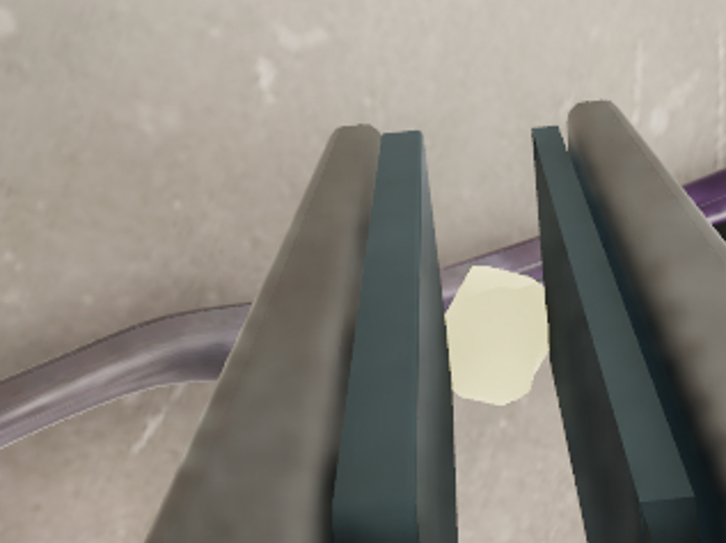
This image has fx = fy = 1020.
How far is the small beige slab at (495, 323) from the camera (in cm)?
8.2
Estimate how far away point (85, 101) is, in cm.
12.0
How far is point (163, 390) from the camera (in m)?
0.132
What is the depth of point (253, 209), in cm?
13.2
